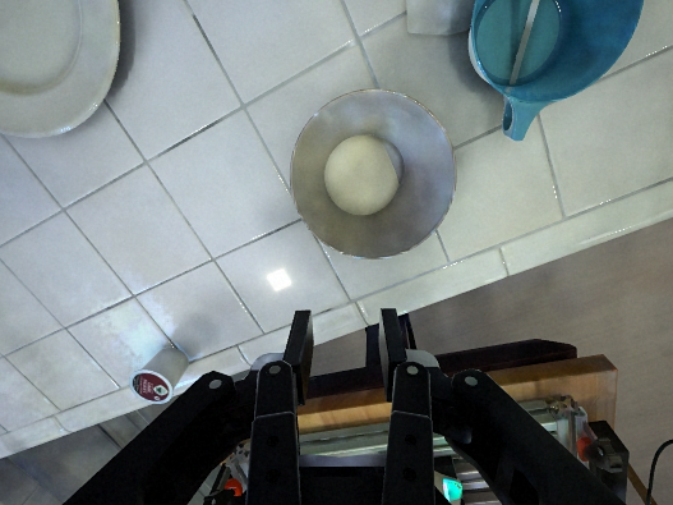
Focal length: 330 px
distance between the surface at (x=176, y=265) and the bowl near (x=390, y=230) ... 23.4cm
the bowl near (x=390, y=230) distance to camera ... 28.8cm
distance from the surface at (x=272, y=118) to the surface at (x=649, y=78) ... 30.8cm
